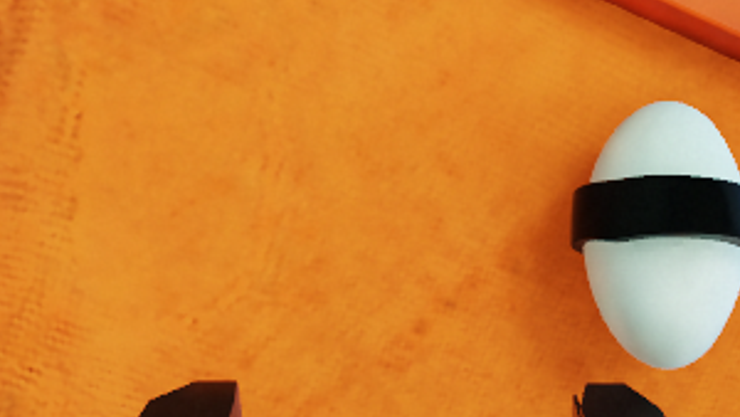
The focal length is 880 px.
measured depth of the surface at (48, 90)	19 cm
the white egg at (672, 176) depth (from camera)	17 cm
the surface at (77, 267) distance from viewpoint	19 cm
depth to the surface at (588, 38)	21 cm
